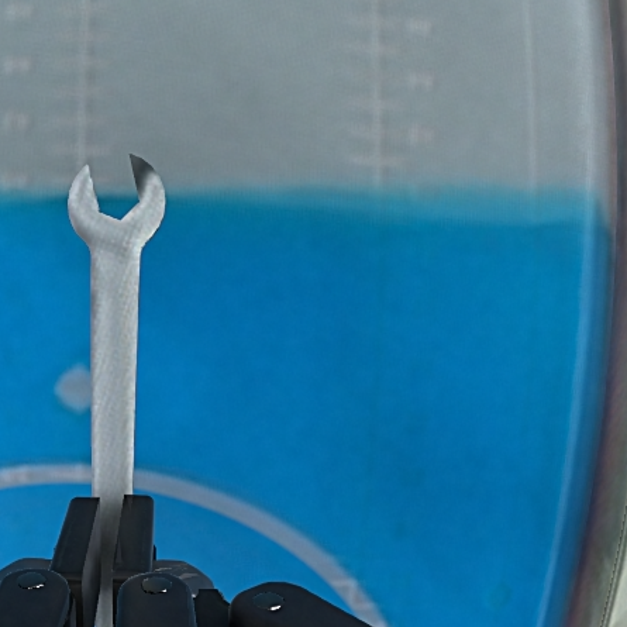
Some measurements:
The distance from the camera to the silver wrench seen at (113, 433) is 15.1 cm.
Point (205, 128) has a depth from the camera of 23.5 cm.
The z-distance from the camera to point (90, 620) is 12.9 cm.
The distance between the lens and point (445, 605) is 26.4 cm.
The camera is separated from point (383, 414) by 25.3 cm.
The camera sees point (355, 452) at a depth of 25.2 cm.
